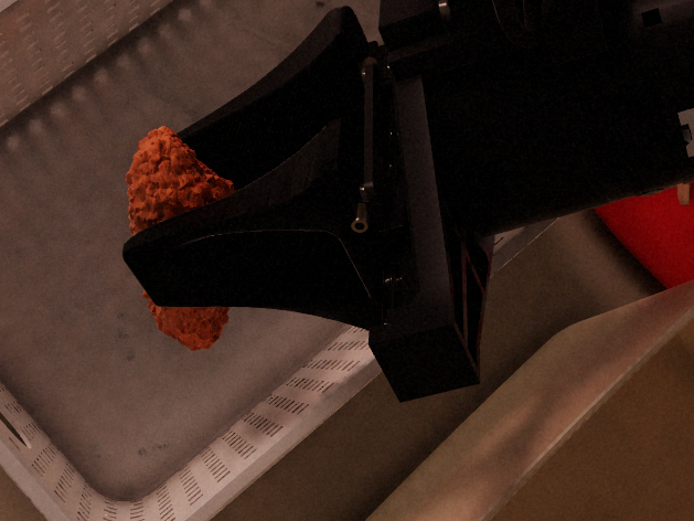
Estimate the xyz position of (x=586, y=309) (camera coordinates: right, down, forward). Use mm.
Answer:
(92, 19, 431)

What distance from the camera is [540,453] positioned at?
274 mm

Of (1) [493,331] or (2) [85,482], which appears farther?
(1) [493,331]

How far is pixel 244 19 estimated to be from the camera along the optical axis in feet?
1.358

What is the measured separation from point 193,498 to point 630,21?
0.176 m

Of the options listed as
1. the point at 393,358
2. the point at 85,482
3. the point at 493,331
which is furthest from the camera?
the point at 493,331

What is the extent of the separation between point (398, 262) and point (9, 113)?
17.6 cm

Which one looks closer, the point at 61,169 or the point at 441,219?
the point at 441,219

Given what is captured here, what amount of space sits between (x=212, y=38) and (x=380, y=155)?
156mm

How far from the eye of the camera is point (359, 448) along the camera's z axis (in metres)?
0.405

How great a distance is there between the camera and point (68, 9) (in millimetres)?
344

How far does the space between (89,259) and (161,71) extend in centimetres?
7.3

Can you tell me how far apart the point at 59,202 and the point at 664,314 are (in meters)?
0.209

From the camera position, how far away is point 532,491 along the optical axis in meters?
0.414

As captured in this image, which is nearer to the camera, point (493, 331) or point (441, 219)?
point (441, 219)

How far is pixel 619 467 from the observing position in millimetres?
422

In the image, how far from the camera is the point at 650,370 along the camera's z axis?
1.409 ft

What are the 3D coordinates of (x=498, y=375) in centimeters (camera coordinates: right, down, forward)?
(5.7, 4.3, 42.0)

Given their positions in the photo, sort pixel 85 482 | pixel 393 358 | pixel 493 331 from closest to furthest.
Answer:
pixel 393 358, pixel 85 482, pixel 493 331

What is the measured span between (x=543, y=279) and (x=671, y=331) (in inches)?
5.83

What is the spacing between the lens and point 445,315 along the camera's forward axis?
0.773ft

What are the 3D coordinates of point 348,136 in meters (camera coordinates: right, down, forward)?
(0.000, -0.030, 0.274)

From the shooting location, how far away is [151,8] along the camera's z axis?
0.398 meters
